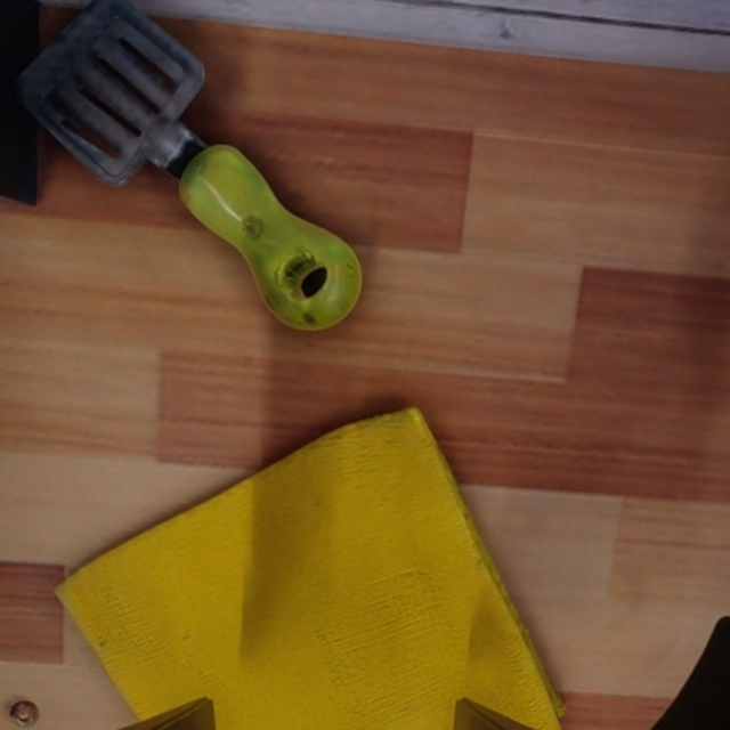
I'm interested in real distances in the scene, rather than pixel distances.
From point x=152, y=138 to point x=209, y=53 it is 0.029 meters.
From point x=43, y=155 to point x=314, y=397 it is 0.087 meters.
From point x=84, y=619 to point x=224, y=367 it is 0.076 meters.
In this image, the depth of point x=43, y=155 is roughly 0.142 meters.
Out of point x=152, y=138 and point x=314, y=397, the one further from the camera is point x=314, y=397.
